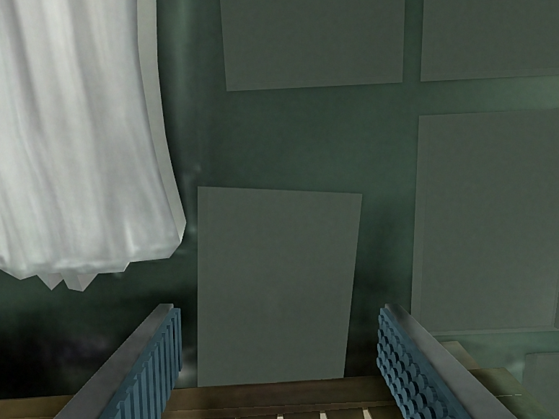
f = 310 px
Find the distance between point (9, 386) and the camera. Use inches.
5.5in
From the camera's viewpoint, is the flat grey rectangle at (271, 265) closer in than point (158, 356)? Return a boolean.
False
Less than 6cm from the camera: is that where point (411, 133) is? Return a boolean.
False
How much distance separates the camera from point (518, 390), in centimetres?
10.9cm
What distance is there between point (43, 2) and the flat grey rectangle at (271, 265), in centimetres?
11.1cm
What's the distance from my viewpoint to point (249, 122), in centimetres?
11.3cm
